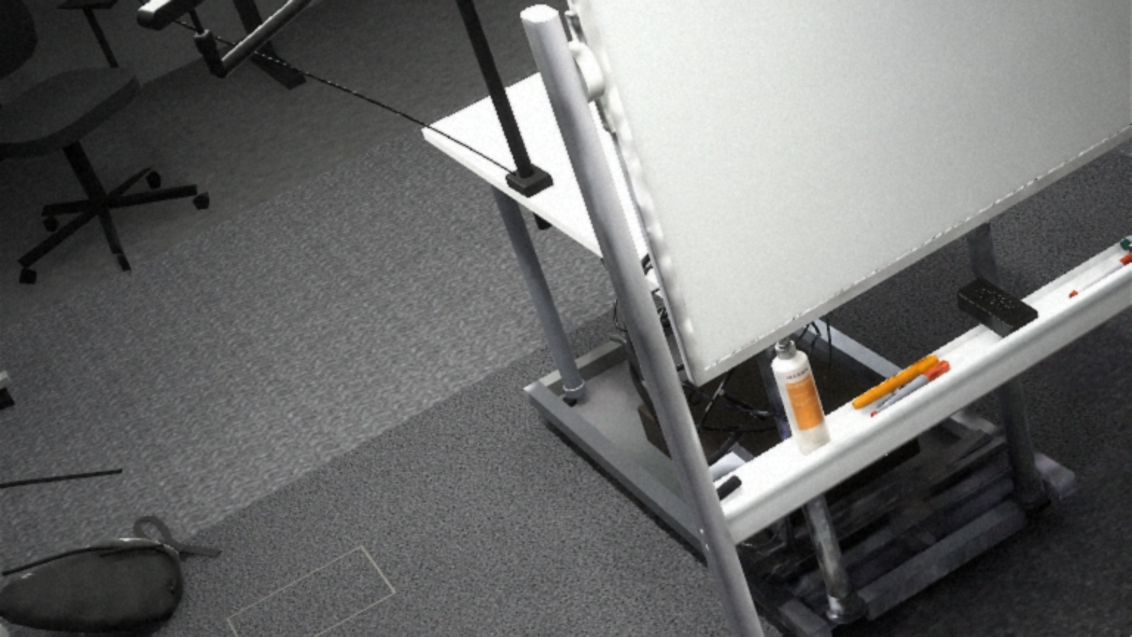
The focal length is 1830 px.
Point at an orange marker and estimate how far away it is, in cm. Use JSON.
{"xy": [896, 384], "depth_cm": 251.4}
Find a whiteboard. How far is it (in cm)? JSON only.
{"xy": [832, 145], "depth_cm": 225.0}
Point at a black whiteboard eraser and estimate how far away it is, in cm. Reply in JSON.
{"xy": [988, 297], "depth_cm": 257.5}
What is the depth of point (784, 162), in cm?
222.7
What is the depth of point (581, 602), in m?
3.59
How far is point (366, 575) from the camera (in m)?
3.88
